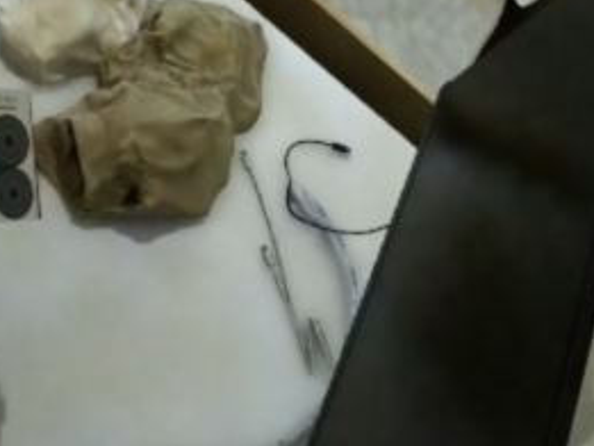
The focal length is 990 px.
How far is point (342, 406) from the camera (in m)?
0.952
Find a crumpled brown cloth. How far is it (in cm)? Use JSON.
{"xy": [208, 60], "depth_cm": 128.3}
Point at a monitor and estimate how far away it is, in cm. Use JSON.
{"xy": [515, 171], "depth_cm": 89.4}
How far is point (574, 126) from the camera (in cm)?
84.0
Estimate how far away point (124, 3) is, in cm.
123.9
